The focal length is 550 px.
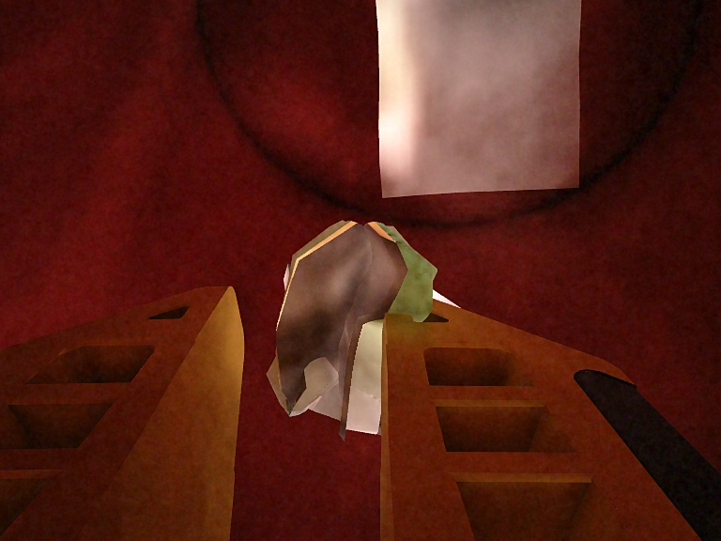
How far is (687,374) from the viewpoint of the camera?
0.142 m

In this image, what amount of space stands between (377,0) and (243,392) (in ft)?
0.431

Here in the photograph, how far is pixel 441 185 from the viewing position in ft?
0.712

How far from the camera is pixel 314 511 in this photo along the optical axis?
162mm

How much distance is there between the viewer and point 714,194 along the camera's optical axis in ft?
0.493

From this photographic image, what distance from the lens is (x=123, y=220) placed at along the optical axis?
0.537 ft

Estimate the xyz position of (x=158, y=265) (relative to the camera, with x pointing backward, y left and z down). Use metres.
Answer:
(-0.172, 0.064, -0.002)

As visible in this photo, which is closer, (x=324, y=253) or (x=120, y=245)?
(x=324, y=253)

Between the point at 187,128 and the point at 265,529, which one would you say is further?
the point at 187,128

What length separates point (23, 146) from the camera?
0.427 feet

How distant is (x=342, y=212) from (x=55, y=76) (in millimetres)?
121

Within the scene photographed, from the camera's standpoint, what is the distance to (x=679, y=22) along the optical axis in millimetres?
163

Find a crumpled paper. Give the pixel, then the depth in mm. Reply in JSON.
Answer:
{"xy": [339, 283], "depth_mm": 80}

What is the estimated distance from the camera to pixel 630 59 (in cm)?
17.3

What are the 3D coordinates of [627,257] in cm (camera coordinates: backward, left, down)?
(-17.5, -8.5, -0.4)

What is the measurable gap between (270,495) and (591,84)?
0.165 meters

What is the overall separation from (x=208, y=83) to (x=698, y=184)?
16.3 centimetres

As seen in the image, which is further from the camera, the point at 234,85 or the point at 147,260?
the point at 234,85
